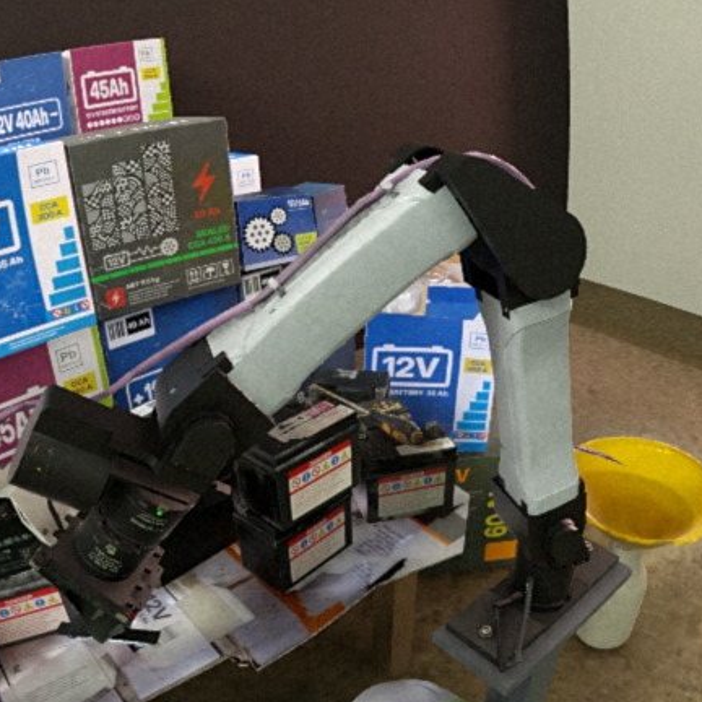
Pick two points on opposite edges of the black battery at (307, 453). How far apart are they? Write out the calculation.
Real span: about 14.3 cm
Opposite edges: (240, 495), (360, 422)
Apparent span = sqrt((360 - 240)^2 + (495 - 422)^2) = 140 px
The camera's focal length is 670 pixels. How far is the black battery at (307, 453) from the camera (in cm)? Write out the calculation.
Depth = focal length * real span / apparent span = 670 * 14.3 / 140 = 68.4 cm
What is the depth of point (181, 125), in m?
0.733
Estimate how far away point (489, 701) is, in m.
0.707
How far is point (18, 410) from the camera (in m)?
0.508
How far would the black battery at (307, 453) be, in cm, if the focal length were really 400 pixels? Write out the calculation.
Depth = focal length * real span / apparent span = 400 * 14.3 / 140 = 40.9 cm
